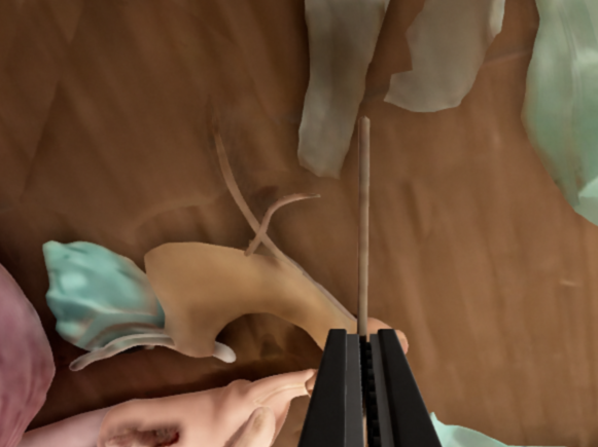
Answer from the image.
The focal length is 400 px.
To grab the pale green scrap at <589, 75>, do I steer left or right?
right
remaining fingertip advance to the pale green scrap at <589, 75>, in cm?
4.3
